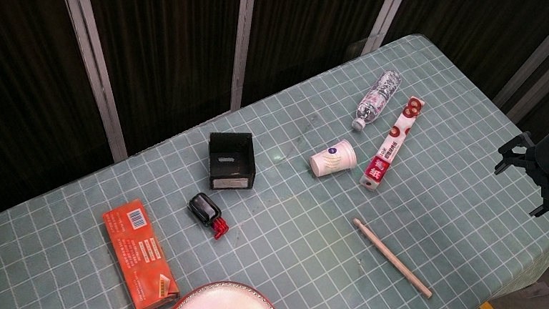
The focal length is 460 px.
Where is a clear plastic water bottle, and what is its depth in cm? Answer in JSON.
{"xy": [377, 104], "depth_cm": 122.3}
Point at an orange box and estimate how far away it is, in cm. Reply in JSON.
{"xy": [150, 259], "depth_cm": 95.1}
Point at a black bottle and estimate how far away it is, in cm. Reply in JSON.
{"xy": [202, 214], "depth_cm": 101.8}
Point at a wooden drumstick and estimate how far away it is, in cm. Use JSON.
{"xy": [398, 264], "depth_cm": 104.2}
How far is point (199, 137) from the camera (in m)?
1.166
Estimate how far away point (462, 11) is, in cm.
162.8
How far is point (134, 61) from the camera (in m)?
1.430
